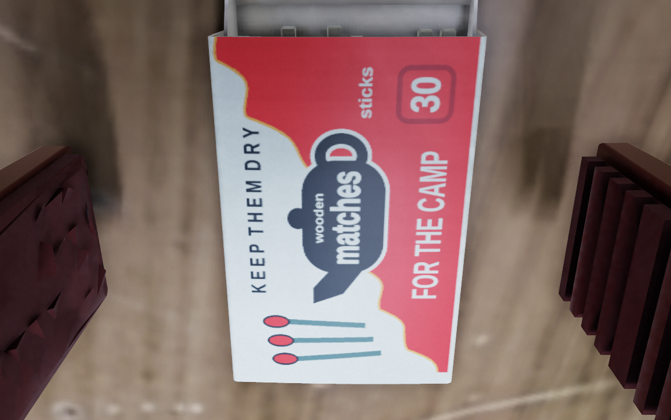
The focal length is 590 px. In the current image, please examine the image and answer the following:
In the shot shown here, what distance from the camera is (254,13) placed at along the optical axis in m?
0.08

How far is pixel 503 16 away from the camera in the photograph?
0.09 meters

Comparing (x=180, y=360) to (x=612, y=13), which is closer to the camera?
(x=612, y=13)

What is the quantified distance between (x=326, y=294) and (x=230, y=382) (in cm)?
3.5

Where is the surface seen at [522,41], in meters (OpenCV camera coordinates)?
(0.027, -0.025, 0.087)

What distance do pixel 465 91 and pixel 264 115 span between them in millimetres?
26

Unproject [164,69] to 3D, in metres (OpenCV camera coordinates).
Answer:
(-0.026, -0.021, 0.088)

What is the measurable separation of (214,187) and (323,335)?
2.9 centimetres

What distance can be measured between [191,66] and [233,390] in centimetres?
6.0

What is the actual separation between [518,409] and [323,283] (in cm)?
5.3

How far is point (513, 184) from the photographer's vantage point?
0.312ft

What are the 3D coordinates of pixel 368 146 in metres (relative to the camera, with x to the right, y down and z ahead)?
(0.004, -0.008, 0.079)

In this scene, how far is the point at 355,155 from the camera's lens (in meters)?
0.08

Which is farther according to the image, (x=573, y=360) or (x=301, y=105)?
(x=573, y=360)

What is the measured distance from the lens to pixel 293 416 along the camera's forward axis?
4.45 inches

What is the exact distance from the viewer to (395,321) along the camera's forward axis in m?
0.09

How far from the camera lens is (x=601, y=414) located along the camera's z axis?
113mm

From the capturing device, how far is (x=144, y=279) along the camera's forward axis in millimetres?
101

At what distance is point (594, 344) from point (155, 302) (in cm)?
7.0

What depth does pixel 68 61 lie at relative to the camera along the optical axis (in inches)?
3.43

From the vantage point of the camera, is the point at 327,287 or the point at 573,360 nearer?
the point at 327,287
